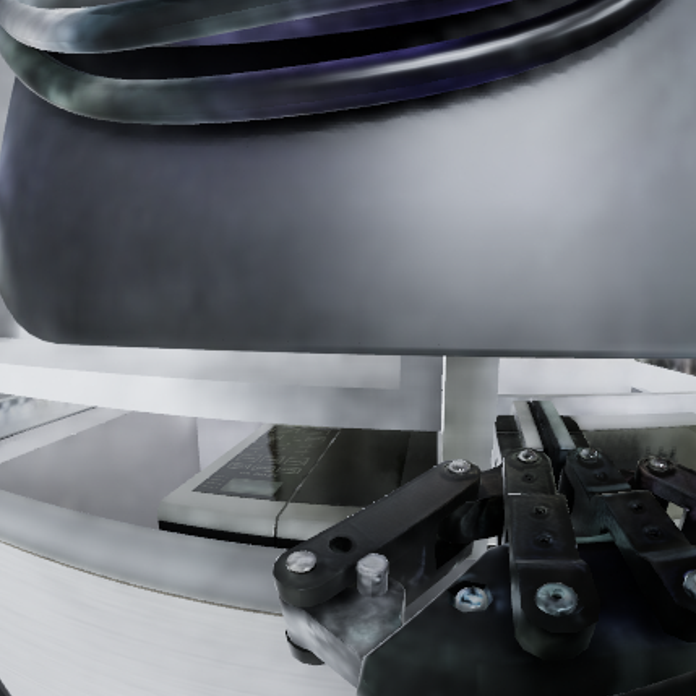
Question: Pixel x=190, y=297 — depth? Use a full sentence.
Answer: Seen from the camera, pixel x=190, y=297 lies at a depth of 0.073 m.

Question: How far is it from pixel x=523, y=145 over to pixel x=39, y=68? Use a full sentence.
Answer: The 3D distance between pixel x=523, y=145 and pixel x=39, y=68 comes to 0.085 m.

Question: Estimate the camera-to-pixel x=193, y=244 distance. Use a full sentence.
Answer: In camera coordinates, pixel x=193, y=244 has a depth of 0.072 m.

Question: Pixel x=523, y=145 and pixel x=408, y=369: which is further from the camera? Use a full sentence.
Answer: Measured from the camera, the farther of pixel x=523, y=145 and pixel x=408, y=369 is pixel x=408, y=369.

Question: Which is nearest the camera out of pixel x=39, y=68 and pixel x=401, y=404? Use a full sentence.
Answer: Pixel x=39, y=68 and pixel x=401, y=404 differ in depth, and the closer of them is pixel x=39, y=68.

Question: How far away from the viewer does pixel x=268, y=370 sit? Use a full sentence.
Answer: Pixel x=268, y=370 appears at a camera distance of 0.225 m.

